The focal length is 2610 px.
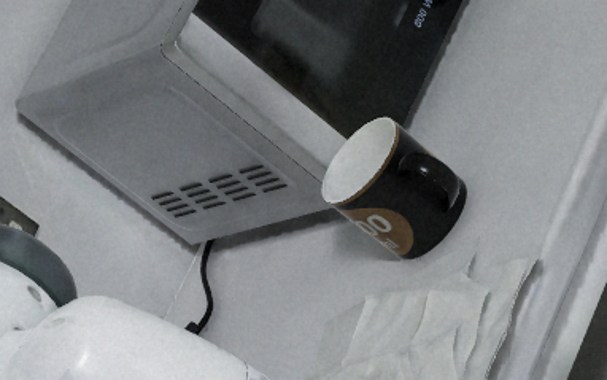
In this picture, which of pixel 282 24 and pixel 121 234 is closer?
pixel 282 24

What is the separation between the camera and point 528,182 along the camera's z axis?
2.19m

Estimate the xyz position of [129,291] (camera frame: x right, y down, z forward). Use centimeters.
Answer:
(-17.0, 10.0, 255.7)

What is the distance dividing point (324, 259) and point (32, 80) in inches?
13.28

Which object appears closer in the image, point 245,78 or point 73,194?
point 245,78

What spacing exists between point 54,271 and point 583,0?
92.5 cm

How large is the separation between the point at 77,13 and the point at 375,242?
39.3 centimetres

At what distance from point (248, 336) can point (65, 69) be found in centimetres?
30.1

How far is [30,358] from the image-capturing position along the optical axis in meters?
1.40

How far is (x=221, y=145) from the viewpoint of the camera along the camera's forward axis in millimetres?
2371

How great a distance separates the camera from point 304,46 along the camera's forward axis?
7.677 ft

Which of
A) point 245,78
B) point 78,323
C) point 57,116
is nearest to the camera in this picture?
point 78,323

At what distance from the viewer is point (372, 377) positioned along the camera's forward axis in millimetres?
2149

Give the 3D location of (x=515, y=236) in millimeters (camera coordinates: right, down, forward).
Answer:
(174, 38, 2149)

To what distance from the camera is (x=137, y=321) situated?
4.616 feet

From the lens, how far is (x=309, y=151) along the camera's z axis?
7.627 feet

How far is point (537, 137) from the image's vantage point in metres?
2.22
